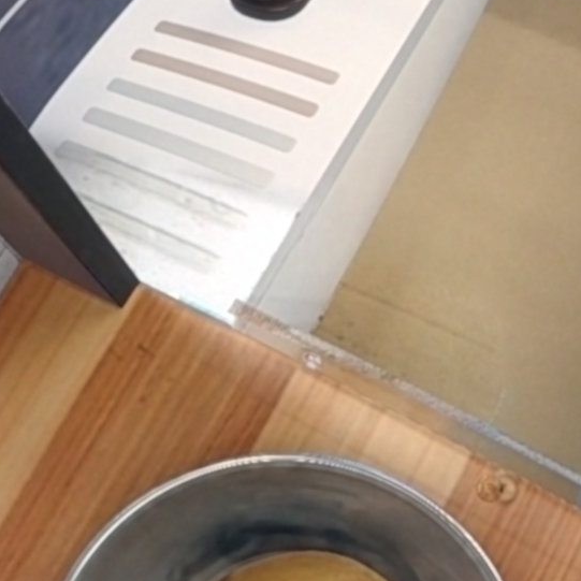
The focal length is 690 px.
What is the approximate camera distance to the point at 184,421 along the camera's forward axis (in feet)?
0.682

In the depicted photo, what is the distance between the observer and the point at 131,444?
20.6cm

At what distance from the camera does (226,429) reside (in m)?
0.206

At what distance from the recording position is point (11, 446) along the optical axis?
8.23 inches

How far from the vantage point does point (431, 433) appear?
0.657 feet

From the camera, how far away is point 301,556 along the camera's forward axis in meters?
0.155

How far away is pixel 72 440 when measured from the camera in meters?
0.208

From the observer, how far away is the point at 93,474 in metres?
0.203

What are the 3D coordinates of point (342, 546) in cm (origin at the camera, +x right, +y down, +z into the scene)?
(1.6, 7.2, 18.7)

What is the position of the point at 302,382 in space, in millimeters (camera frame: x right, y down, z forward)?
(4, 28, 210)

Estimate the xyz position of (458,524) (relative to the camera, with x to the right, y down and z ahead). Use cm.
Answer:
(3.9, 5.2, 14.7)

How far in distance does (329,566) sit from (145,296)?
0.376ft

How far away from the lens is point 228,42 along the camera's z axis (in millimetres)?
271
